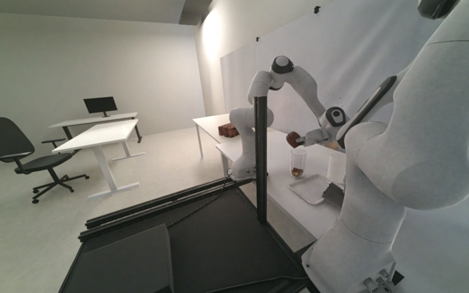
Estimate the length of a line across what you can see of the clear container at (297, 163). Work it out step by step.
Real size ~ 16.8 cm
Endpoints: (297, 178), (298, 149)
Size in pixels = sqrt((298 - 297)**2 + (178 - 149)**2) = 29 px
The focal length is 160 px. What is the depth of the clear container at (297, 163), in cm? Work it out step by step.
Depth = focal length * real size / size in pixels = 160 * 16.8 / 29 = 92.7 cm
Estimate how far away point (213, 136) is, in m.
1.77
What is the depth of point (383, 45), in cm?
87.3
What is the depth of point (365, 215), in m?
0.35
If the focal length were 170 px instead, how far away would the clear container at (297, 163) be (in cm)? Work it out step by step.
Depth = focal length * real size / size in pixels = 170 * 16.8 / 29 = 98.5 cm
